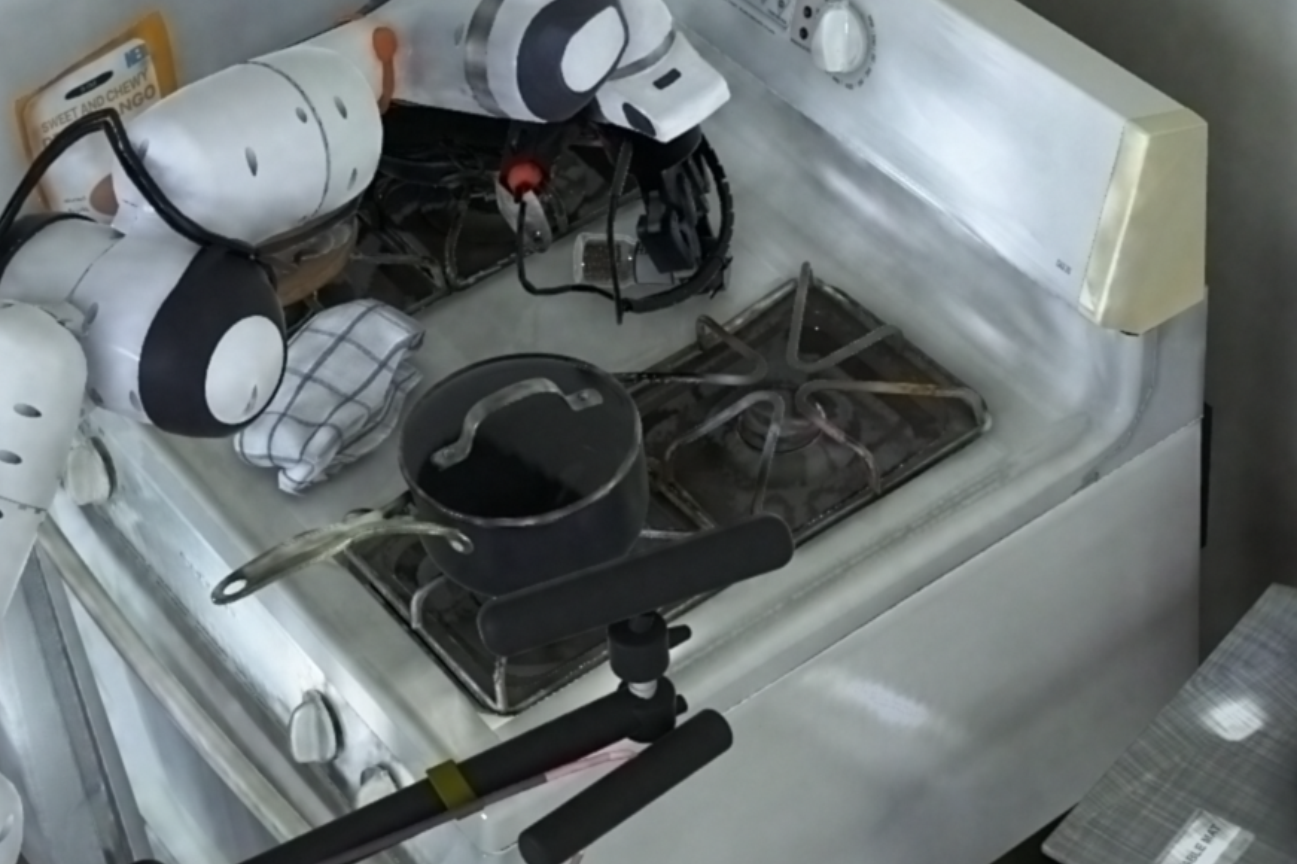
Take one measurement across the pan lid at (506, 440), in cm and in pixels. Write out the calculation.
Physical size ≈ 16.6 cm
Edges: (397, 440), (638, 440)
Size in pixels = 638 - 397 = 241 px
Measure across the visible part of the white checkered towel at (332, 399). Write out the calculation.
Physical size ≈ 16.4 cm
Edges: (282, 488), (386, 304)
Size in pixels = √((386 - 282)² + (488 - 304)²) = 211 px
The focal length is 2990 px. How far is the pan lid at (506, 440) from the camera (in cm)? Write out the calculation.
Distance from the camera = focal length · physical size / size in pixels = 2990 · 16.6 / 241 = 206.0 cm
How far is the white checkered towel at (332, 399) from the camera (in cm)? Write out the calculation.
Distance from the camera = focal length · physical size / size in pixels = 2990 · 16.4 / 211 = 232.4 cm
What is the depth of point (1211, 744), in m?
2.13
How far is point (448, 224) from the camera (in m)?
2.46
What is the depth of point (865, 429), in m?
2.22
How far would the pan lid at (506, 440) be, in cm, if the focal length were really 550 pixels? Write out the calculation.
Distance from the camera = focal length · physical size / size in pixels = 550 · 16.6 / 241 = 37.9 cm
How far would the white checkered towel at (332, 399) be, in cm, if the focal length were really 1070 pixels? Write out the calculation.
Distance from the camera = focal length · physical size / size in pixels = 1070 · 16.4 / 211 = 83.2 cm
